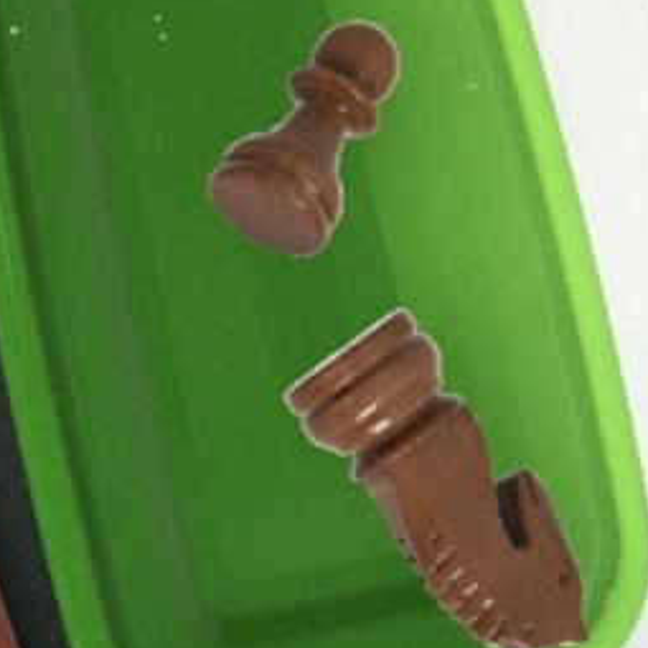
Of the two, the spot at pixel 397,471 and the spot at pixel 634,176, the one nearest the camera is the spot at pixel 397,471.
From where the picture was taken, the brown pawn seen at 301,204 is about 0.247 metres away.
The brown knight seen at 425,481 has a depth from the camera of 0.245 metres.
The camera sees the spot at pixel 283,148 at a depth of 0.249 metres.
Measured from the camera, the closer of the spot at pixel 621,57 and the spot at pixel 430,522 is the spot at pixel 430,522.
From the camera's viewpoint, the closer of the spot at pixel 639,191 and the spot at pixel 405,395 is the spot at pixel 405,395.
